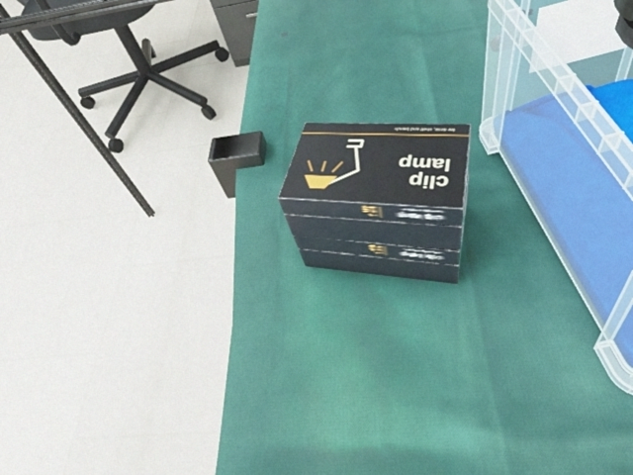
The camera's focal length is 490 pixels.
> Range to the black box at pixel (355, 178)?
about 384 mm
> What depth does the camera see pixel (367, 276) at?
about 451 mm
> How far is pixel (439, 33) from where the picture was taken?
about 645 mm
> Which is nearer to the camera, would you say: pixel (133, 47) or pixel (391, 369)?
pixel (391, 369)
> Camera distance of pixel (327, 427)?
about 379 mm
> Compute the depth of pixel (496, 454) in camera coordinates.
about 344 mm
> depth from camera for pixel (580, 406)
about 352 mm
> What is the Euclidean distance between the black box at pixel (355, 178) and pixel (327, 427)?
about 195 mm
